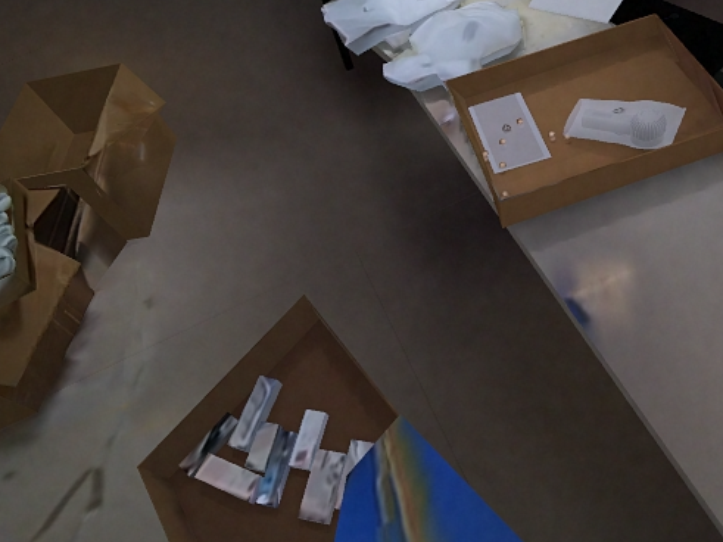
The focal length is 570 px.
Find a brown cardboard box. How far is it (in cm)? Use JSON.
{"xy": [622, 50], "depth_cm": 115.2}
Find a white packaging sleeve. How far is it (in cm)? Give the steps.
Pixel: (491, 128)
Opposite edges: (483, 143), (534, 122)
Size in pixels = √((534 - 483)² + (143 - 122)²) = 55 px
True size ≈ 10.6 cm
Distance from the camera = focal length · true size / size in pixels = 570 · 10.6 / 55 = 109.9 cm
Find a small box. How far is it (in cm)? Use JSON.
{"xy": [281, 473], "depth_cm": 122.2}
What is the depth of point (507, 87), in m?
1.15
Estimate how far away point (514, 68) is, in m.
1.12
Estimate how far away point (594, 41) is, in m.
1.13
